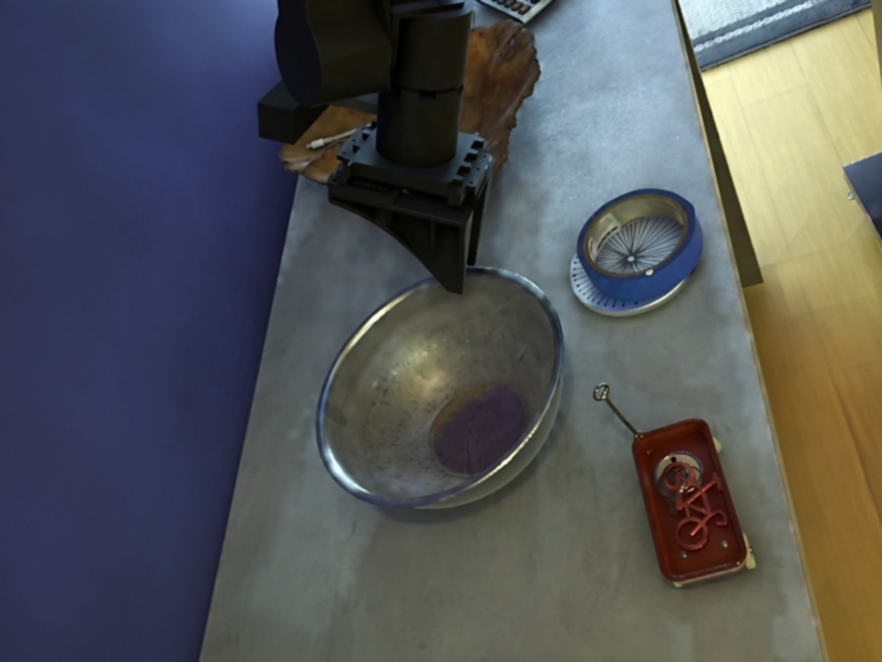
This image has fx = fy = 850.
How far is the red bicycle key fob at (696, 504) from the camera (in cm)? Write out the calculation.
Real size: about 5.3 cm
Opposite edges: (687, 463), (705, 545)
Apparent size = sqrt((705 - 687)^2 + (545 - 463)^2) = 84 px
Depth = focal length * real size / apparent size = 850 * 5.3 / 84 = 53.6 cm
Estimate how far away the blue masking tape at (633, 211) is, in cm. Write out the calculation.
Real size: about 9.2 cm
Opposite edges: (586, 272), (697, 216)
Apparent size = sqrt((697 - 586)^2 + (272 - 216)^2) = 124 px
Depth = focal length * real size / apparent size = 850 * 9.2 / 124 = 63.1 cm
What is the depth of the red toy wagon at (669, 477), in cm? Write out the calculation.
Real size: about 5.0 cm
Opposite edges: (641, 489), (719, 459)
Apparent size = sqrt((719 - 641)^2 + (489 - 459)^2) = 84 px
Depth = focal length * real size / apparent size = 850 * 5.0 / 84 = 50.6 cm
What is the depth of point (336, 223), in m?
0.902
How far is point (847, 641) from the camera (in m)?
1.160
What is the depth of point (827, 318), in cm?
144.2
